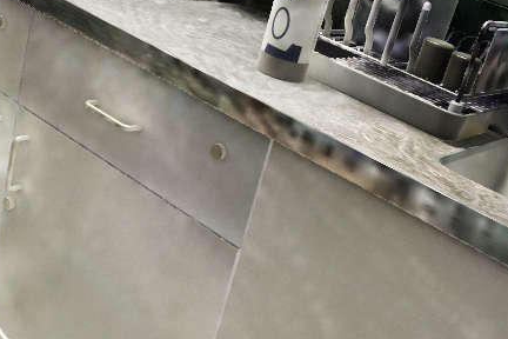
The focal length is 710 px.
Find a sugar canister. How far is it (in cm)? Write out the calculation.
Location: (288, 52)
Edges: (271, 9), (321, 24)
Apparent size = √((321 - 271)² + (24 - 9)²) = 52 px
Physical size ≈ 7.4 cm
Depth = focal length × physical size / apparent size = 710 × 7.4 / 52 = 101.0 cm
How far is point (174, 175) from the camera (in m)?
1.026
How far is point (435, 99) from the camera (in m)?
1.130
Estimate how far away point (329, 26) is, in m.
1.082
